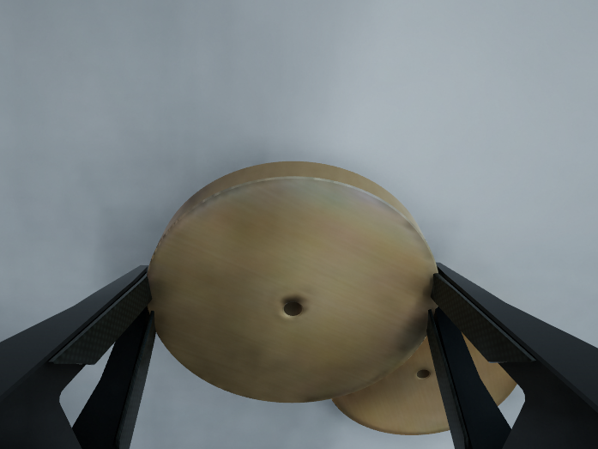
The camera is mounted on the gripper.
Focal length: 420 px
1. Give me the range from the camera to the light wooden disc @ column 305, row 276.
126 mm
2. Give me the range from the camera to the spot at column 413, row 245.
121 mm
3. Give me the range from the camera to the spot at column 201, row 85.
143 mm
